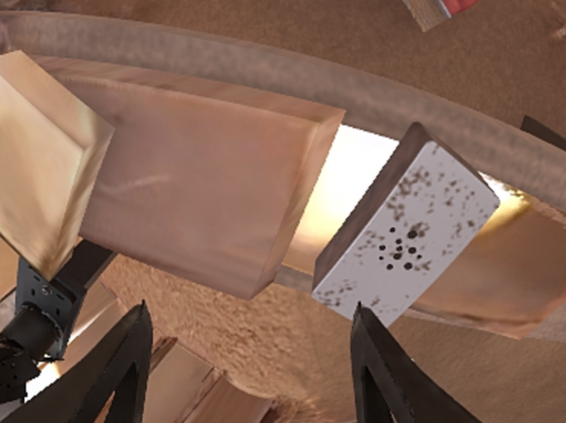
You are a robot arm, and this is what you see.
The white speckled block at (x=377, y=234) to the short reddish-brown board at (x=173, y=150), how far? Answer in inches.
5.0
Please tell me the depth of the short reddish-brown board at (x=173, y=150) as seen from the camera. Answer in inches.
7.8
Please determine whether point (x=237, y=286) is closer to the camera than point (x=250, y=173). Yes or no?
No.
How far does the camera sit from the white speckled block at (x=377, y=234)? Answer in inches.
7.6
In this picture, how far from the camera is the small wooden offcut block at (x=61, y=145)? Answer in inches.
6.6
